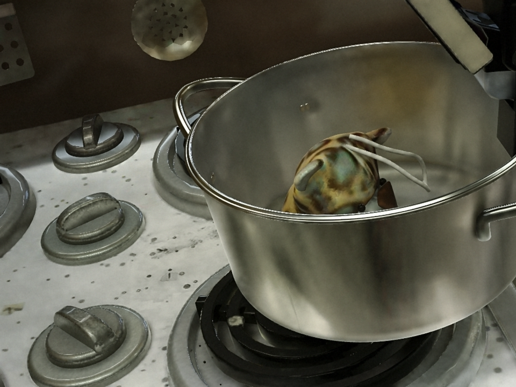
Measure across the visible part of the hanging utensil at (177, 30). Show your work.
True span ≈ 4.2 cm
Opposite edges: (131, 30), (206, 30)
Apparent span = 206 - 131 = 75 px
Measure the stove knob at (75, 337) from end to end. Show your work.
True span ≈ 3.5 cm
Opposite edges: (46, 336), (124, 340)
Apparent span = √((124 - 46)² + (340 - 336)²) = 78 px
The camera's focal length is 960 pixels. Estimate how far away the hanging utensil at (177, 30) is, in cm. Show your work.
Depth = focal length × true span / apparent span = 960 × 4.2 / 75 = 53.8 cm
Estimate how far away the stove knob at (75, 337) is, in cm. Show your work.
Depth = focal length × true span / apparent span = 960 × 3.5 / 78 = 43.1 cm
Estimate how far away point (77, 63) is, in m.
0.605
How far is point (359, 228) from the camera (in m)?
0.293
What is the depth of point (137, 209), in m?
0.507
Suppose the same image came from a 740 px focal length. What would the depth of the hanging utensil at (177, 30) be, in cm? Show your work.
Depth = focal length × true span / apparent span = 740 × 4.2 / 75 = 41.4 cm
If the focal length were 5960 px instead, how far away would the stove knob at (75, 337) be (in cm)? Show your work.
Depth = focal length × true span / apparent span = 5960 × 3.5 / 78 = 267.4 cm
